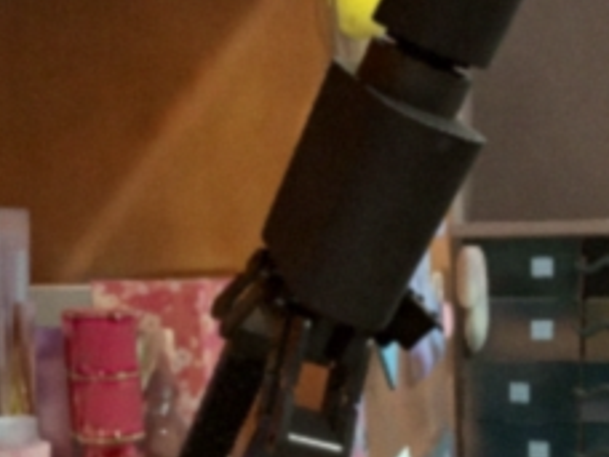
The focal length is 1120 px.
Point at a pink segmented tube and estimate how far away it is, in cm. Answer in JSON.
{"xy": [108, 388], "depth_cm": 63.3}
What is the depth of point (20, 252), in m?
0.662
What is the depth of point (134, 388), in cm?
65.4
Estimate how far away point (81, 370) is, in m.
0.632
